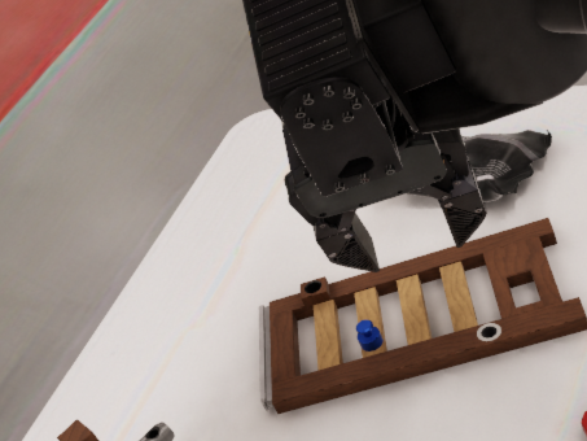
Prompt: What distance separates pixel [298, 336] from pixel [384, 323]? Use cm. Round it. Tell me briefly.
Response: ~7 centimeters

Prompt: Determine the distance from pixel [12, 263] to pixel [170, 179]. Use cm. Round it. Tell me briefly.
Response: Close to 44 centimeters.

Prompt: Pixel [175, 236] is how far from the camera? Use cm. Round it. Tell me briefly.
Response: Looks like 92 centimeters.

Prompt: Depth ordering question: pixel [298, 336] in front of pixel [170, 179] relative to the camera? Answer yes or no.
Response: Yes.

